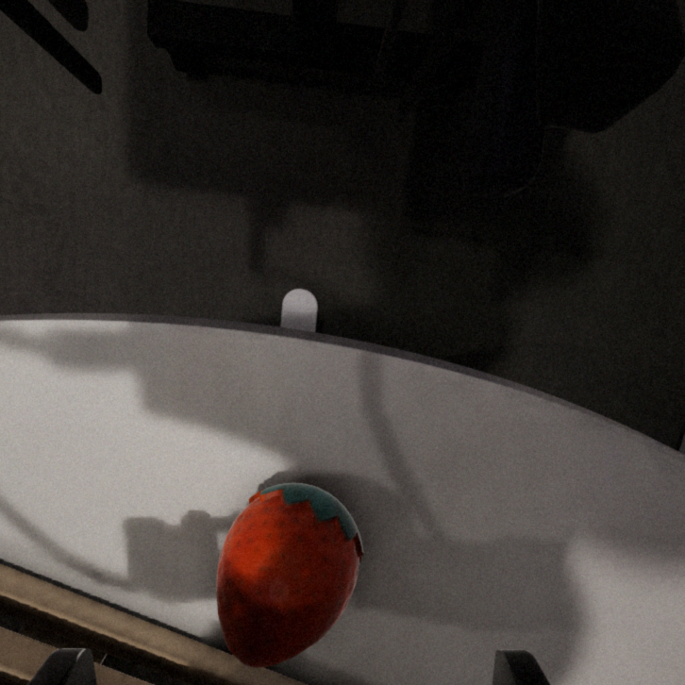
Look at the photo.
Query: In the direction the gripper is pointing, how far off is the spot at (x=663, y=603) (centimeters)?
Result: About 4.6cm, forward only.
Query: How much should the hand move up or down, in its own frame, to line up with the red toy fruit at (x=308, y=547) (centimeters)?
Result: The gripper should go 1.3cm up.
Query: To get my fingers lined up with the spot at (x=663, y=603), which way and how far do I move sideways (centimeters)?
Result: My estimate is 13.9cm right.
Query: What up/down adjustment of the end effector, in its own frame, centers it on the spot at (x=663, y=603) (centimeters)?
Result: Shift 3.8cm down.
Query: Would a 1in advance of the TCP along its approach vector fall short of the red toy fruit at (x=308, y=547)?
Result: no
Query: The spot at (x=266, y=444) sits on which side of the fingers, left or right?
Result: Easy: left.
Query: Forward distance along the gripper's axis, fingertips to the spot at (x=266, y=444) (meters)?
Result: Still 0.045m.
